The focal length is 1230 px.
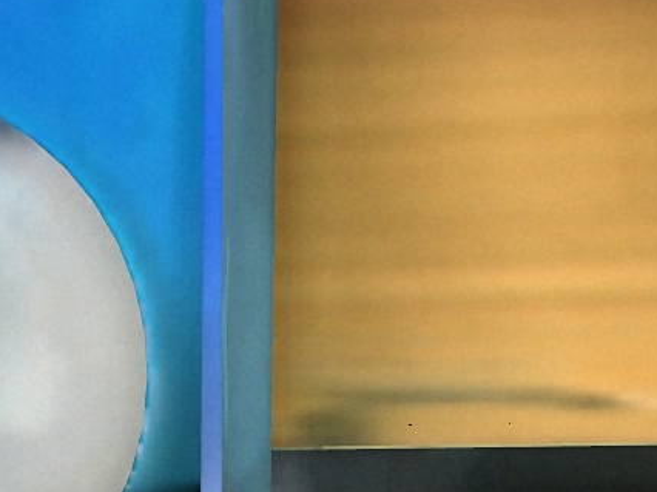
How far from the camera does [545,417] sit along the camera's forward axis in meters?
0.122

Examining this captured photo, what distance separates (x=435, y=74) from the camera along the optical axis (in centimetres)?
12.6

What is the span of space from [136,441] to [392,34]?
0.160 ft

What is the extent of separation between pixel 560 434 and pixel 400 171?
30 millimetres

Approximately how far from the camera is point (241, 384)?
95 mm

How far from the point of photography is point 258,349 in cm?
11.0

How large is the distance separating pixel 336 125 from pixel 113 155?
3.7cm

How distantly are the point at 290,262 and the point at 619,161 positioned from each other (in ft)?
0.112

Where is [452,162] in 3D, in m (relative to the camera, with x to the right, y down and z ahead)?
(0.012, -0.008, 0.125)

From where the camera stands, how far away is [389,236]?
0.409 ft

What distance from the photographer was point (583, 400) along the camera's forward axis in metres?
0.122

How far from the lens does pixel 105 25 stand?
9.5 cm

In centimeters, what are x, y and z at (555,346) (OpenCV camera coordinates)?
(2.2, 1.0, 12.3)

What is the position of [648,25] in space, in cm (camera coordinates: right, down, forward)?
(3.2, -2.2, 12.6)

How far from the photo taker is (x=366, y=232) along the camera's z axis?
125 millimetres

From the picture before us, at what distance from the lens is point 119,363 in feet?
0.401
